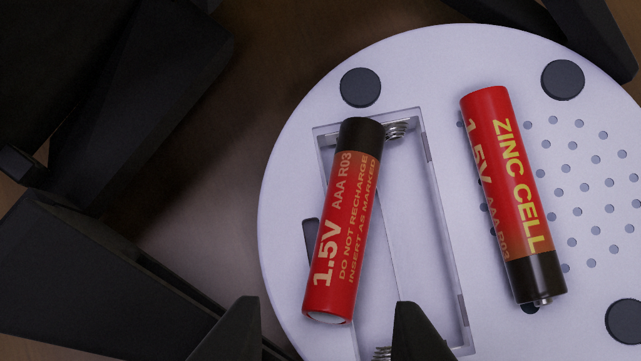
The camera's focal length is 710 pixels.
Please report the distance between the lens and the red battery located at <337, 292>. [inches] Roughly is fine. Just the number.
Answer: 5
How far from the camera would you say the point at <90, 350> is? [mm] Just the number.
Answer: 110
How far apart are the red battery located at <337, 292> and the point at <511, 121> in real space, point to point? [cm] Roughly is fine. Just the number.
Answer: 5
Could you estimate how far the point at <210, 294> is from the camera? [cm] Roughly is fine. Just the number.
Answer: 19
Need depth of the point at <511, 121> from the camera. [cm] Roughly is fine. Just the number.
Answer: 14
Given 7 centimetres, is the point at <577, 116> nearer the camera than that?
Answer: nope
